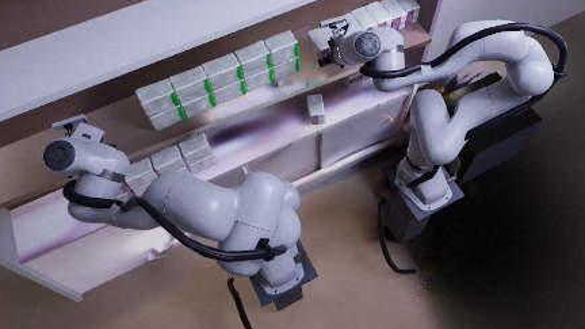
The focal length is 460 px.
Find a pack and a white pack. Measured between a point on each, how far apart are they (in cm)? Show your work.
Pack: at (318, 114), depth ≈ 181.2 cm
White pack: at (192, 149), depth ≈ 164.7 cm
Offset in the image plane ≈ 46.7 cm
Depth offset = 181.2 - 164.7 = 16.5 cm
Total distance = √(offset in the image plane² + depth offset²) = √(46.7² + 16.5²) = 49.5 cm
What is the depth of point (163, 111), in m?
1.412
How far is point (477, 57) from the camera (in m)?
1.262
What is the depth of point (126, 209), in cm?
99.7
